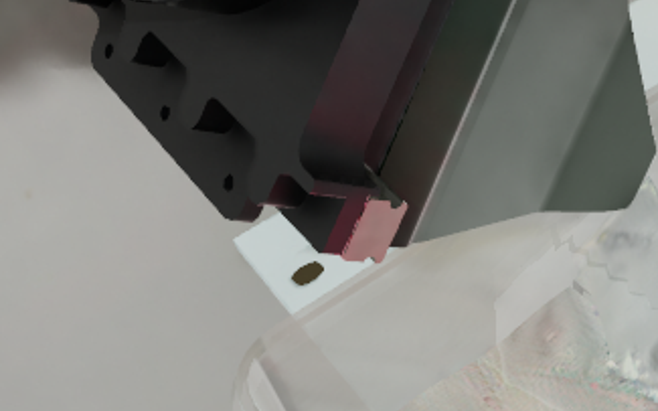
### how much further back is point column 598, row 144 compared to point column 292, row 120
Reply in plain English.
70 millimetres, approximately.

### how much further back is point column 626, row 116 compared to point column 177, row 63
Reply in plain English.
40 millimetres, approximately.

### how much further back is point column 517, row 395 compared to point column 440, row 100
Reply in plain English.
61 millimetres, approximately.

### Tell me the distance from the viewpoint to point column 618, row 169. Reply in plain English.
275 millimetres from the camera.

